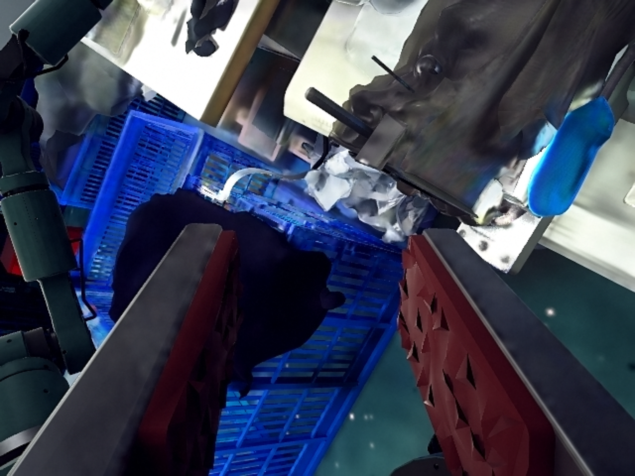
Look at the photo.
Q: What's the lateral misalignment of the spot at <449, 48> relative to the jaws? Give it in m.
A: right: 0.089 m
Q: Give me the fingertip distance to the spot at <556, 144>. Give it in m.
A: about 0.289 m
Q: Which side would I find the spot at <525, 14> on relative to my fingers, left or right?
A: right
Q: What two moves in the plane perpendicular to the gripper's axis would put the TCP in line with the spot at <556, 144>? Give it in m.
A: right: 0.166 m / down: 0.025 m
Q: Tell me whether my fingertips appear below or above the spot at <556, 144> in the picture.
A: below
